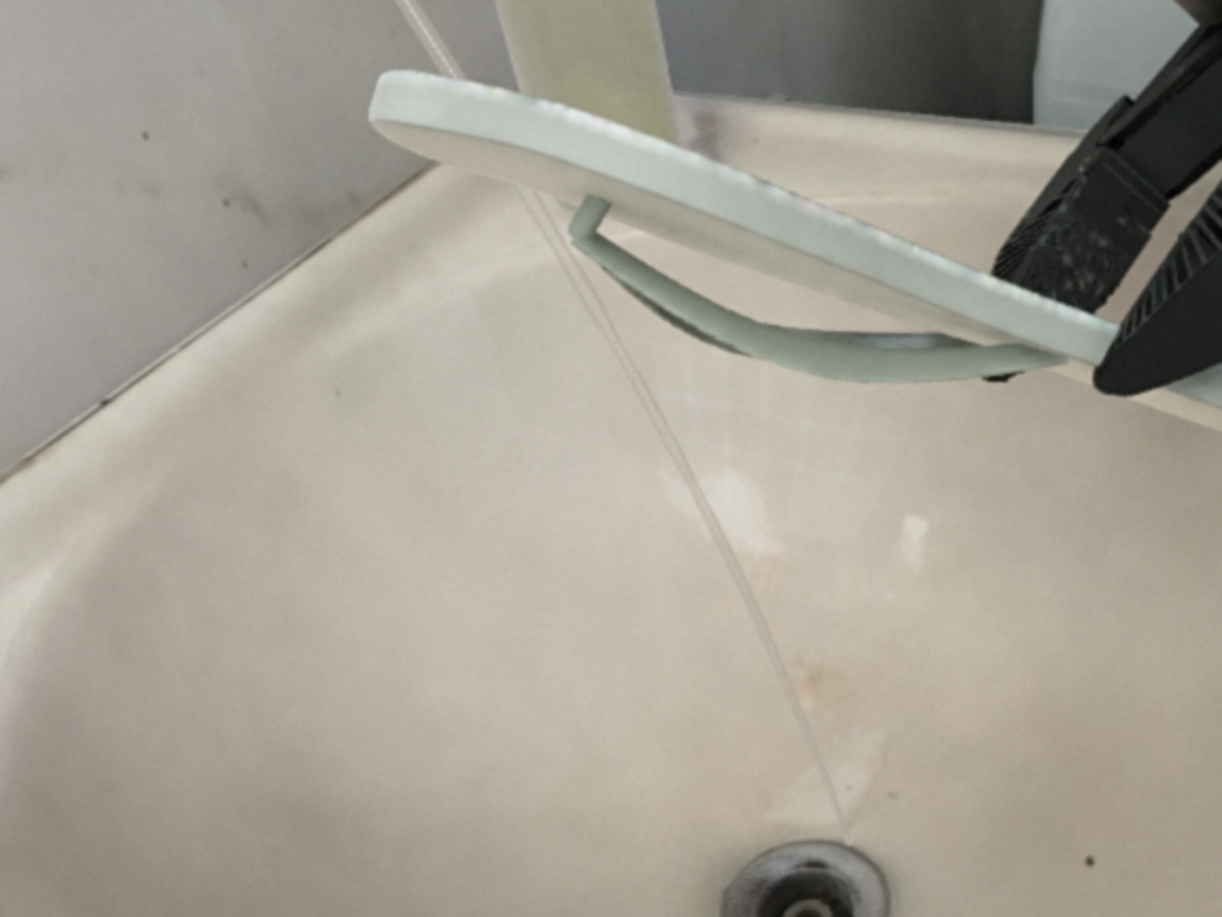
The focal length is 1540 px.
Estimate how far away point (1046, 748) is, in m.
0.582
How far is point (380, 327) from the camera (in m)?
0.612
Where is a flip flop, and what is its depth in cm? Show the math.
Position in the image: (1023, 332)
Edge pixels: (369, 113), (1009, 373)
Apparent span = √((1009 - 369)² + (373 - 113)²) = 691 px
Physical span ≈ 15.7 cm
Distance from the camera = focal length · physical span / apparent span = 1540 · 15.7 / 691 = 35.0 cm
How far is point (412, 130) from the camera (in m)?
0.324
